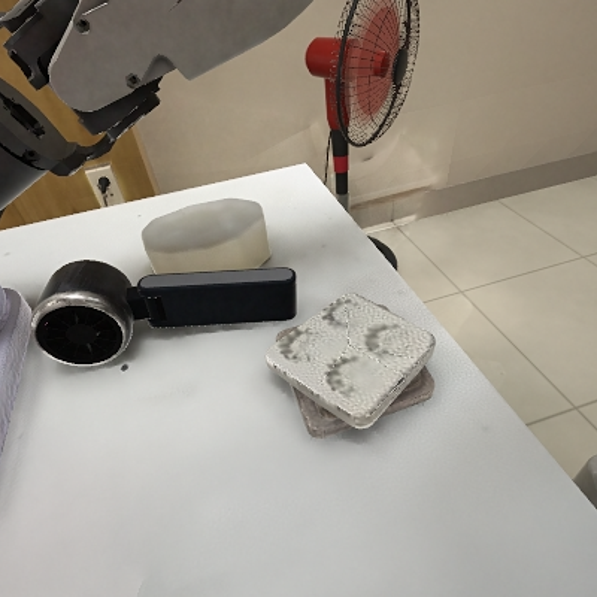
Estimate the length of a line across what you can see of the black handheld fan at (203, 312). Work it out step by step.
Real size ~ 16.8 cm
Endpoints: (32, 312), (297, 312)
Size in pixels = 297 - 32 = 265 px
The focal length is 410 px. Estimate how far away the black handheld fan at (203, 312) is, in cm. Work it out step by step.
Distance = focal length * real size / size in pixels = 410 * 16.8 / 265 = 26.0 cm
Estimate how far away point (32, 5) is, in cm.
20.3
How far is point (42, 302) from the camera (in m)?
0.251
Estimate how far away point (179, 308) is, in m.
0.283
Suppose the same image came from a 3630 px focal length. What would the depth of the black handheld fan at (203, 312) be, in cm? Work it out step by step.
Distance = focal length * real size / size in pixels = 3630 * 16.8 / 265 = 230.1 cm
